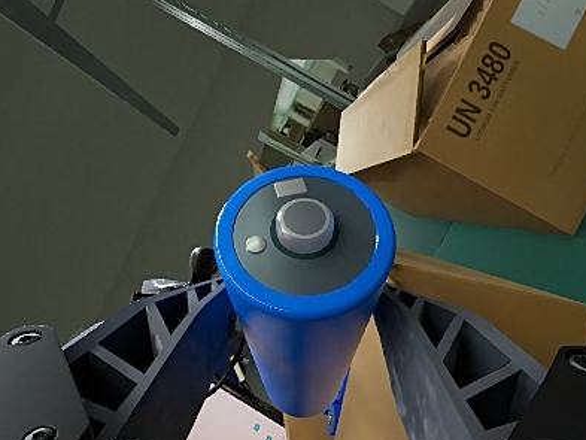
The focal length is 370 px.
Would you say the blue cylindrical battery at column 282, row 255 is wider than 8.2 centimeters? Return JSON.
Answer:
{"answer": false}
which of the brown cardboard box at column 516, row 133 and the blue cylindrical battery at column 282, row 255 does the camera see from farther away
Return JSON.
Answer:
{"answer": "brown cardboard box"}
